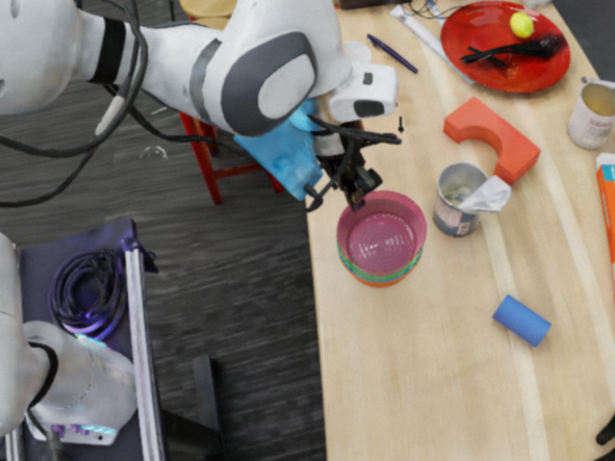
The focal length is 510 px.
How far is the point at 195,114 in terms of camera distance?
47.8 centimetres

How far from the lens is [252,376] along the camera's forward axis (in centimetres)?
164.9

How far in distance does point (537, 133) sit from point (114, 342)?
801mm

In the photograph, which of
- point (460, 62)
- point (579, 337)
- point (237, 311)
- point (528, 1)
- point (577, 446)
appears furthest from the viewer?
point (237, 311)

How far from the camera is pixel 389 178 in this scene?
811 millimetres

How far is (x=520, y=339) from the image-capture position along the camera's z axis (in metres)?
0.67

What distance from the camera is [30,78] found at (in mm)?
280

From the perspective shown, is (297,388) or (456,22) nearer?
(456,22)

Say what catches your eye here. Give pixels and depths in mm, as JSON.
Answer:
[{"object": "pink bowl", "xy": [354, 240], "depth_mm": 720}, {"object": "red arch block", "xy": [515, 152], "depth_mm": 760}]

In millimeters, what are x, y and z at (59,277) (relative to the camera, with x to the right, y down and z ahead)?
(-446, 94, 856)

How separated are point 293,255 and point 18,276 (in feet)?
4.38

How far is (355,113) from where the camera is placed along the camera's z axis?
532 millimetres

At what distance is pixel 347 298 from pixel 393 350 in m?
0.10

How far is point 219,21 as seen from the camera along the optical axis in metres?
1.52

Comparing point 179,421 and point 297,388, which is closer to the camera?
point 179,421

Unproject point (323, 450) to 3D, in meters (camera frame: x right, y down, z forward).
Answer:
(0.063, 0.691, 1.523)

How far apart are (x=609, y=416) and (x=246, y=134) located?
23.68 inches

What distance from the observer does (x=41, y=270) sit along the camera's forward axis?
2.936 feet
